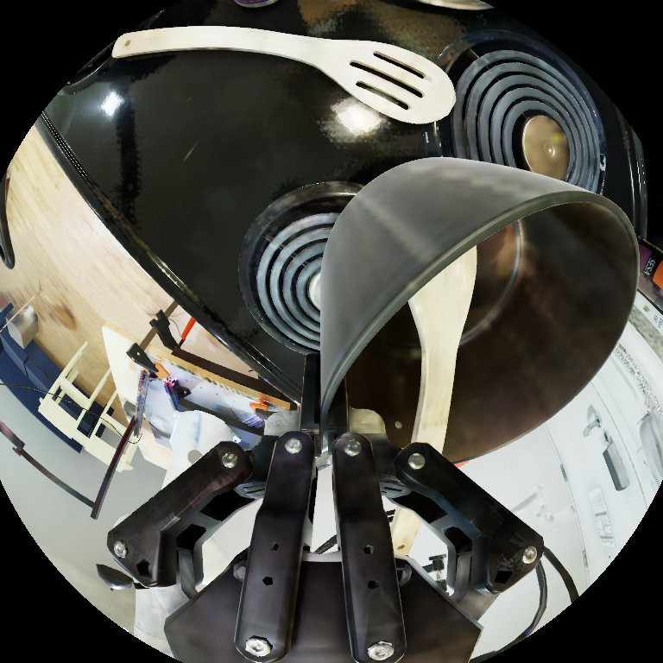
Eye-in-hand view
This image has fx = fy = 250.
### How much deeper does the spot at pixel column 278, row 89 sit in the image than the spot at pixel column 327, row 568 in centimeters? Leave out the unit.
7.6

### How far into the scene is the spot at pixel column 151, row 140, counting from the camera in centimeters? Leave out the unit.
13.0

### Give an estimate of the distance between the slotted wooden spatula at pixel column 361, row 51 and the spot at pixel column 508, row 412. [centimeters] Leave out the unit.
28.3

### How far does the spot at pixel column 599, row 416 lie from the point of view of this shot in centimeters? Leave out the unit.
46.8

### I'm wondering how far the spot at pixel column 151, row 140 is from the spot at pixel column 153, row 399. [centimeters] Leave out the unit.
66.1

